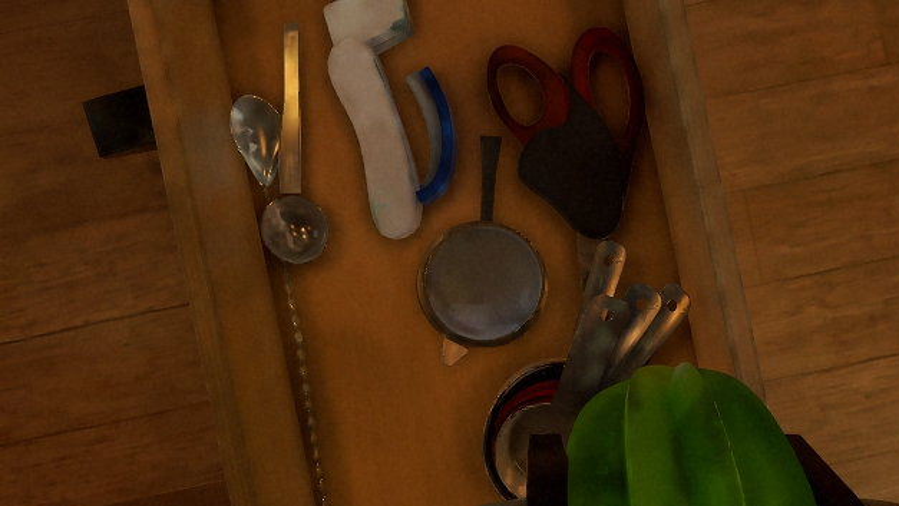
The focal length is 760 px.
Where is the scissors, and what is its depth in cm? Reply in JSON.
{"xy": [549, 165], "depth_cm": 43.9}
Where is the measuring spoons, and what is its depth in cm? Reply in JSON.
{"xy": [300, 242], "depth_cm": 45.1}
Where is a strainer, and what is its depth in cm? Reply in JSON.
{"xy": [501, 291], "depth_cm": 43.1}
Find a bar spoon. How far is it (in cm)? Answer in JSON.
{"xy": [250, 123], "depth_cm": 44.6}
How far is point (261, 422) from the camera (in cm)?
39.4
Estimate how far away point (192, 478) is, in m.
1.045
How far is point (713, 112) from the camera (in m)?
1.076
